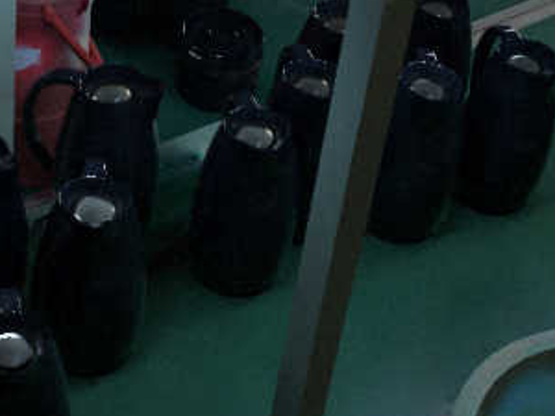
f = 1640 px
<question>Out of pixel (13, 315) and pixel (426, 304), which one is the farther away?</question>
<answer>pixel (426, 304)</answer>
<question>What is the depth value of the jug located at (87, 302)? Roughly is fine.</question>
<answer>approx. 1.8 m</answer>
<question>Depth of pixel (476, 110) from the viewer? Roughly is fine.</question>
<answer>approx. 2.0 m</answer>
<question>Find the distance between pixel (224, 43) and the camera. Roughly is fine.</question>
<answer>approx. 2.2 m</answer>
